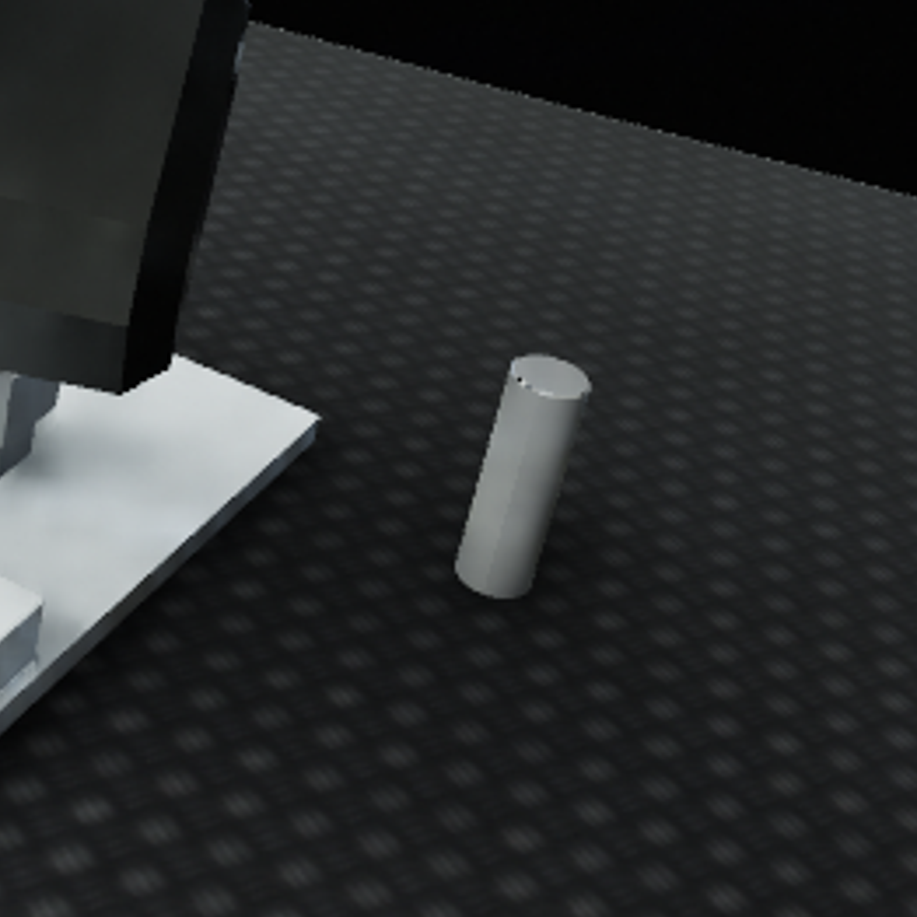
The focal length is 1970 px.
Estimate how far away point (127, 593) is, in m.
0.369
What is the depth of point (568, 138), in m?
0.643
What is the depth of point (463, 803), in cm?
34.5
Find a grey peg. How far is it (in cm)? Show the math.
Location: (516, 446)
Endpoints: (485, 594), (556, 358)
Apparent size = √((556 − 485)² + (594 − 358)²) = 246 px
Real size ≈ 5.1 cm
Distance from the camera = focal length × real size ÷ apparent size = 1970 × 5.1 ÷ 246 = 40.8 cm
